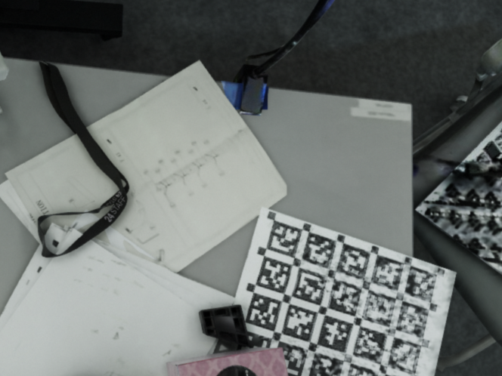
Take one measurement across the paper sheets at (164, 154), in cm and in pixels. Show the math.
True size ≈ 21.1 cm
Edges: (129, 102), (222, 240)
Size in the image = √((222 - 129)² + (240 - 102)²) = 166 px
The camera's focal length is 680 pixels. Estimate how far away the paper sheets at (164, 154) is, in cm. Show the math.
Depth = focal length · true size / size in the image = 680 · 21.1 / 166 = 86.4 cm
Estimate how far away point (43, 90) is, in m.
0.852
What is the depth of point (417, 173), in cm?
121.8
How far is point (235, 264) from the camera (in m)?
0.858
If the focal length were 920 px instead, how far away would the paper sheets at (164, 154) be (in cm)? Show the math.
Depth = focal length · true size / size in the image = 920 · 21.1 / 166 = 116.9 cm
